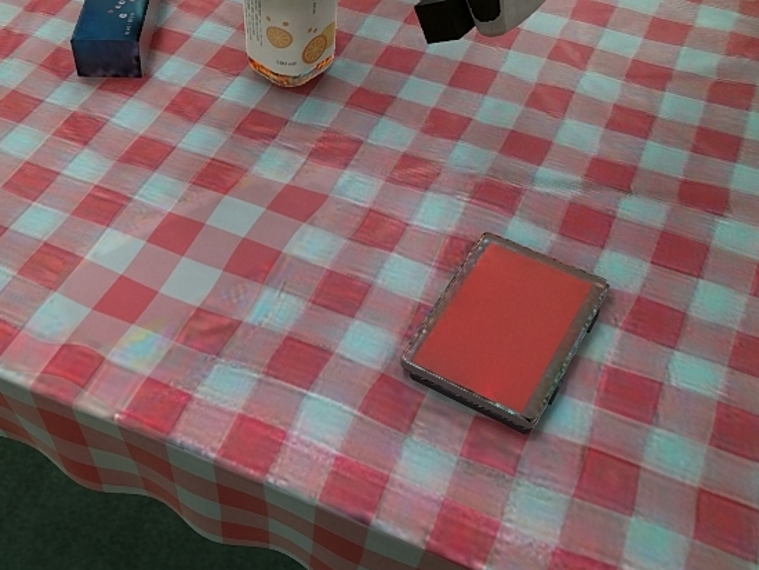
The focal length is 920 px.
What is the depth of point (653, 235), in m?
0.61
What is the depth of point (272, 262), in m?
0.61
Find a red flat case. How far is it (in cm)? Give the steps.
Position in the image: (489, 313)
Opposite edges: (440, 295), (569, 360)
Apparent size = √((569 − 440)² + (360 − 295)²) = 144 px
Physical size ≈ 8.4 cm
Distance = focal length × physical size / apparent size = 920 × 8.4 / 144 = 53.7 cm
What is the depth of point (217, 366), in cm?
55.8
